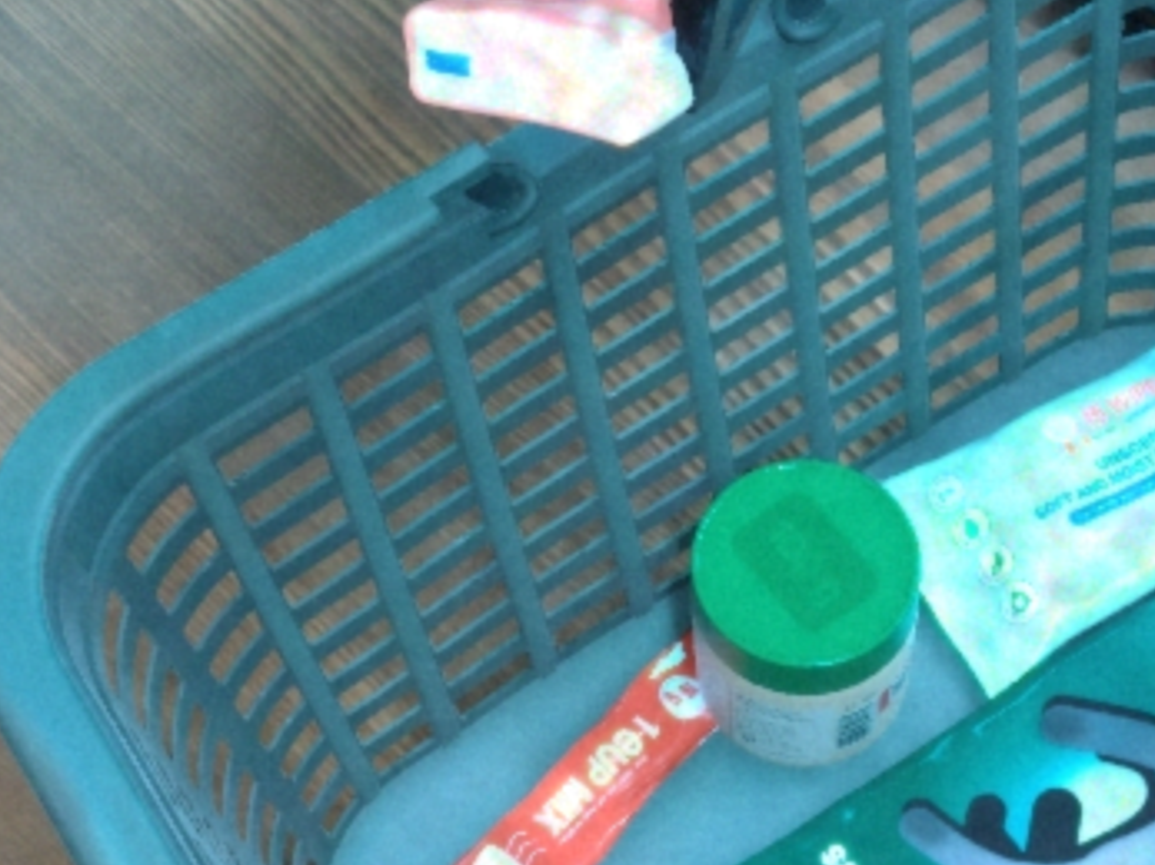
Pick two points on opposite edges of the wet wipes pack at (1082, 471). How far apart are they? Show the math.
True span ≈ 6.9 cm
Opposite edges: (1043, 406), (1152, 588)
Span in pixels = √((1152 − 1043)² + (588 − 406)²) = 212 px
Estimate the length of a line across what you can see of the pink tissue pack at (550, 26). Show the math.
True span ≈ 5.5 cm
Opposite edges: (426, 0), (678, 54)
Span in pixels = √((678 − 426)² + (54 − 0)²) = 258 px
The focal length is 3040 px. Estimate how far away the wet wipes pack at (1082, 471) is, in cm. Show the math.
Distance from the camera = focal length × true span / span in pixels = 3040 × 6.9 / 212 = 98.9 cm
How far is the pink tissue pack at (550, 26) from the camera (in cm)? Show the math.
Distance from the camera = focal length × true span / span in pixels = 3040 × 5.5 / 258 = 64.8 cm
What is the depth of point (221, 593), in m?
1.020
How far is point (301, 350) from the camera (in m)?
0.757
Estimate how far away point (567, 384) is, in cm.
83.8
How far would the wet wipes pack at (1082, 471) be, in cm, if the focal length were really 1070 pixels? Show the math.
Distance from the camera = focal length × true span / span in pixels = 1070 × 6.9 / 212 = 34.8 cm
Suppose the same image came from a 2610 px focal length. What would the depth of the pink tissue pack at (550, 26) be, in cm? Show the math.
Distance from the camera = focal length × true span / span in pixels = 2610 × 5.5 / 258 = 55.6 cm
